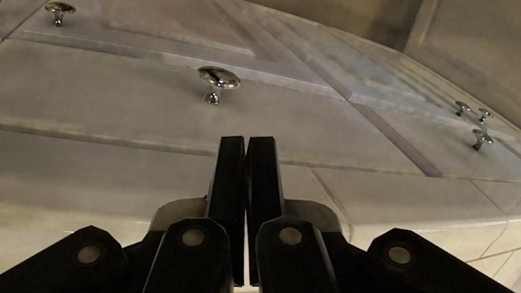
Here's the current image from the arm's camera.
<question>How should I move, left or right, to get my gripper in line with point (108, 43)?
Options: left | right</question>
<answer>left</answer>
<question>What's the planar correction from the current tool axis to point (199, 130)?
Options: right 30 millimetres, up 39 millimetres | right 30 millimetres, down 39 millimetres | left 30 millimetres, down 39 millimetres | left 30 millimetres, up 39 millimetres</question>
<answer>left 30 millimetres, down 39 millimetres</answer>
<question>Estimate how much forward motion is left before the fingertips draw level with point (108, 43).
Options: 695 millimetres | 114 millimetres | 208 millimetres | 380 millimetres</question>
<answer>208 millimetres</answer>
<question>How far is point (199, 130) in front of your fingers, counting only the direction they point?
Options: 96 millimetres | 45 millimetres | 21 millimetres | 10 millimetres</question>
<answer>96 millimetres</answer>
